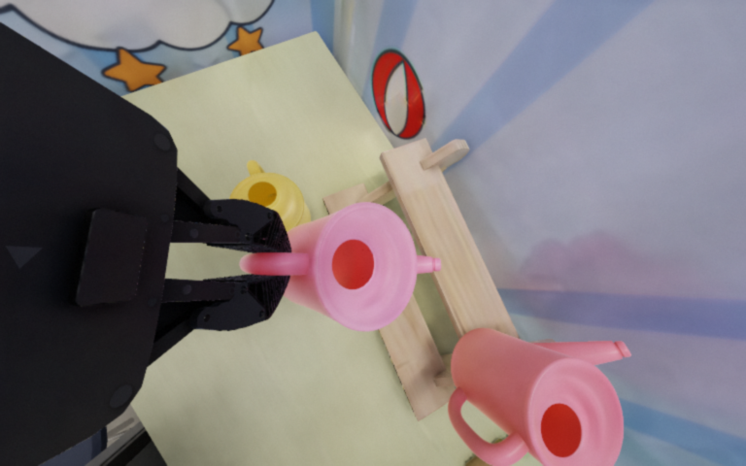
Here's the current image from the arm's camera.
How far away along the pointing direction is the coral pink watering can located at (536, 414) from the gripper fingertips? Measure in inches.
Answer:
1.3
What left-right and up-down translation of the end effector aligns it with the coral pink watering can located at (536, 414), leaving depth alone? Measure in inches.
Answer:
right 8.2 and down 4.8
